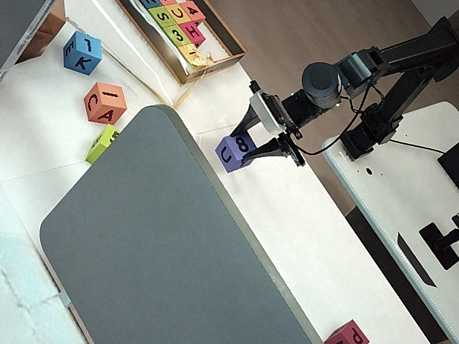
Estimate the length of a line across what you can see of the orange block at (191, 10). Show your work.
Real size ≈ 5.6 cm
Edges: (185, 2), (201, 22)
Apparent size = √((201 − 185)² + (22 − 2)²) = 26 px
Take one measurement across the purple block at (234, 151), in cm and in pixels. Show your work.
Real size ≈ 6.9 cm
Edges: (220, 160), (253, 141)
Apparent size = √((253 − 220)² + (160 − 141)²) = 38 px
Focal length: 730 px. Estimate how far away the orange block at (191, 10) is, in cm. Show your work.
Distance from the camera = focal length × real size / apparent size = 730 × 5.6 / 26 = 157.2 cm
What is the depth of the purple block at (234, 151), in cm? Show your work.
Distance from the camera = focal length × real size / apparent size = 730 × 6.9 / 38 = 132.6 cm
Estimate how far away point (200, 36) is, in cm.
152.5
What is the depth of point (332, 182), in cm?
300.2
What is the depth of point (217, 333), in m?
0.842
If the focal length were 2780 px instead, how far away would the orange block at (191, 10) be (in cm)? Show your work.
Distance from the camera = focal length × real size / apparent size = 2780 × 5.6 / 26 = 598.8 cm
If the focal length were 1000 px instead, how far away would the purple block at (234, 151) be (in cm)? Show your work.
Distance from the camera = focal length × real size / apparent size = 1000 × 6.9 / 38 = 181.6 cm
